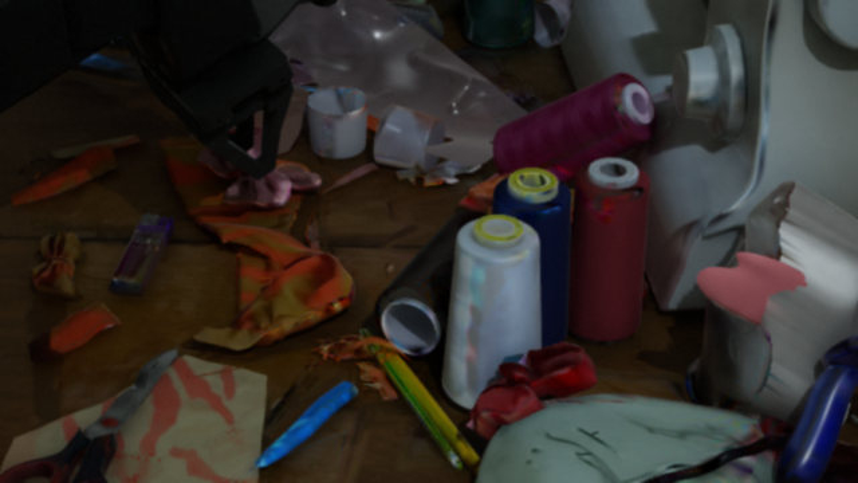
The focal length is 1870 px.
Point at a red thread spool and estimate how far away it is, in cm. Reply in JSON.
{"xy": [599, 263], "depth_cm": 111.6}
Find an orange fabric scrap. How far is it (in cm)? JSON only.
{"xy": [102, 153], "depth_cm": 132.3}
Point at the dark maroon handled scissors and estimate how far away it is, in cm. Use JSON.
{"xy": [97, 444], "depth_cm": 104.1}
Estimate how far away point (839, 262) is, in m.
1.012
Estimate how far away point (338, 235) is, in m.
1.254
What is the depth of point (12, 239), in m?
1.244
